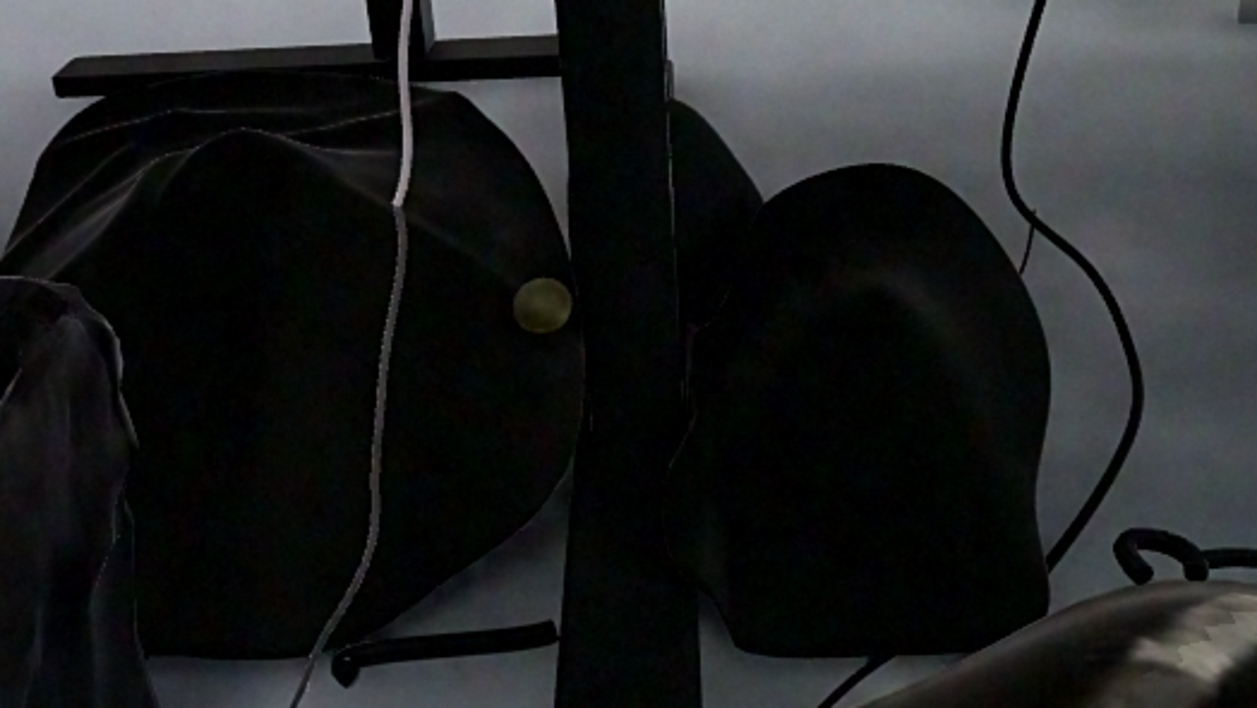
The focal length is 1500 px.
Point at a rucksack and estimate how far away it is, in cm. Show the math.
Position in the image: (828, 375)
Endpoints: (693, 411), (1050, 411)
Size in the image = 1050 - 693 = 357 px
Actual size ≈ 24.4 cm
Distance from the camera = focal length * actual size / size in the image = 1500 * 24.4 / 357 = 102.5 cm
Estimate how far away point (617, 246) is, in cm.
103.2
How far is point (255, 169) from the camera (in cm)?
95.0
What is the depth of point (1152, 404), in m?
1.145
